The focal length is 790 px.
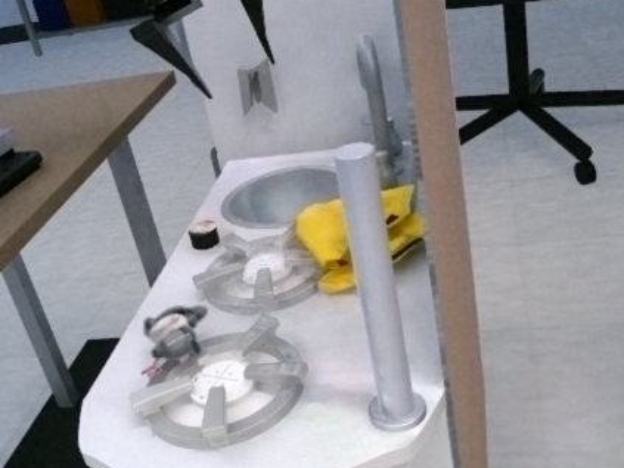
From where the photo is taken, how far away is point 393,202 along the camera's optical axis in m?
0.797

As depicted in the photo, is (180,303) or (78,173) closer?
(180,303)

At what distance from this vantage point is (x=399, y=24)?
0.461m

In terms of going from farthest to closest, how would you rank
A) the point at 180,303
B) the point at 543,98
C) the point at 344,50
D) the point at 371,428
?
the point at 543,98 > the point at 344,50 > the point at 180,303 > the point at 371,428

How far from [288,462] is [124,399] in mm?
169

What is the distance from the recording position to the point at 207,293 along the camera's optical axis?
748mm

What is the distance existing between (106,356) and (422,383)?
1.137 meters

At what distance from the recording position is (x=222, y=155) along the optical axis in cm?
106.3

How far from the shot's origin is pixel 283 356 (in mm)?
639

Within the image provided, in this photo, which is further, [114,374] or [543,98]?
[543,98]

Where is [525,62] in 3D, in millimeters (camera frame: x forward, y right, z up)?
(2036, 550, 440)

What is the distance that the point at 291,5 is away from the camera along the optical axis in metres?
0.948

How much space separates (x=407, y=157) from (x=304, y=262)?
0.811ft

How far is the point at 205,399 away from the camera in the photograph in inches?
23.89

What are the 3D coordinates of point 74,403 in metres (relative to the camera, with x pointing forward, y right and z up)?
(1.484, -0.446, -0.319)

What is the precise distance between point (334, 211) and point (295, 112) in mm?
257

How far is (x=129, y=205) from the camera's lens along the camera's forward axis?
1238 mm
